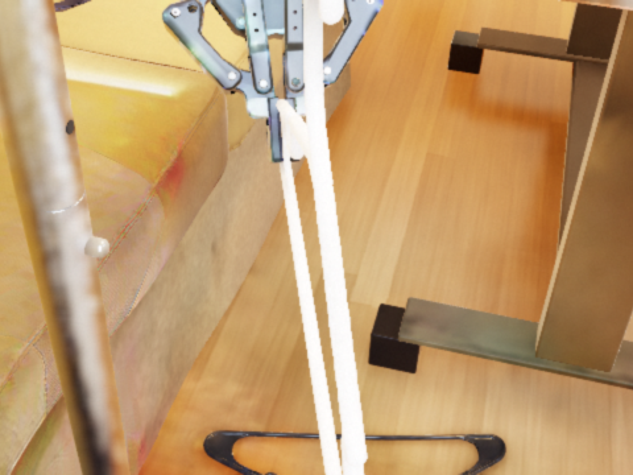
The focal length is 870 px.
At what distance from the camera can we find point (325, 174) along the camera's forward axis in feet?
0.998

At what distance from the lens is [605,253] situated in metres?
1.017

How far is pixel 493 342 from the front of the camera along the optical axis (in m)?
1.169

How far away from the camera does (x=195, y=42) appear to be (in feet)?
1.629

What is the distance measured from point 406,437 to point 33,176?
35.94 inches

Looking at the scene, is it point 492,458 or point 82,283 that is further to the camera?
point 492,458

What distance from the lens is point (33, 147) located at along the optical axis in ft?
1.031

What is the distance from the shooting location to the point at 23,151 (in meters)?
0.315

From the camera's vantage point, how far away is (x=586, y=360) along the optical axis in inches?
44.50

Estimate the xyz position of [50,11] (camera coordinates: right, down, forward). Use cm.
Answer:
(-8.8, -7.5, 29.0)

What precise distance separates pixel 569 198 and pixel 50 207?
121.0 cm

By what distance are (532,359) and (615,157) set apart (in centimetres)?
32.8

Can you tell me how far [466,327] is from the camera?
46.80 inches

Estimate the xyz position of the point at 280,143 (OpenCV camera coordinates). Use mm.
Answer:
(-21, -55, 508)

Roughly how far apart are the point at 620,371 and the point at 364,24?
2.592 feet

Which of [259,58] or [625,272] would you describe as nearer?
[259,58]

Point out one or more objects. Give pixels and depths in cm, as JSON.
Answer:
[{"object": "white plastic hanger", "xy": [325, 206], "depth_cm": 30.0}, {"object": "metal clothes rack", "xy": [67, 264], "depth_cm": 35.3}]

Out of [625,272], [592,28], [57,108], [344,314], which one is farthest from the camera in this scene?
[592,28]
